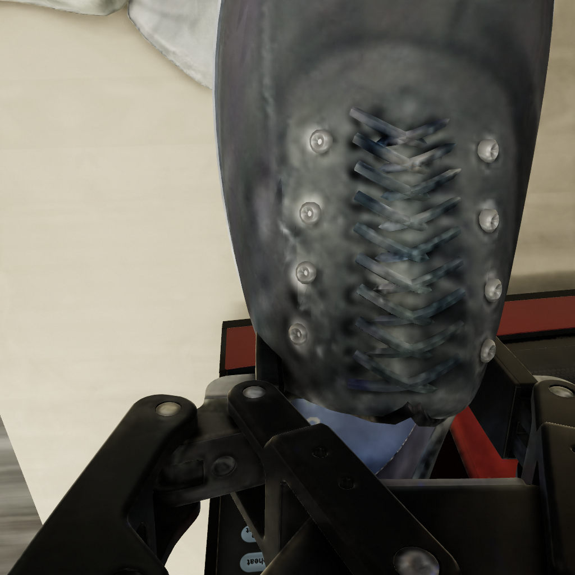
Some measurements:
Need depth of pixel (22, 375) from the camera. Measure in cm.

45.5

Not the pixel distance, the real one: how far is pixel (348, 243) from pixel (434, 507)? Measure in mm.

58

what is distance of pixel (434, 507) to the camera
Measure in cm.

9.5

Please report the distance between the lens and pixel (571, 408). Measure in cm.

12.1

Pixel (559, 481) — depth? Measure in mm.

93

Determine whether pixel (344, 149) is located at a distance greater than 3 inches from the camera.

yes

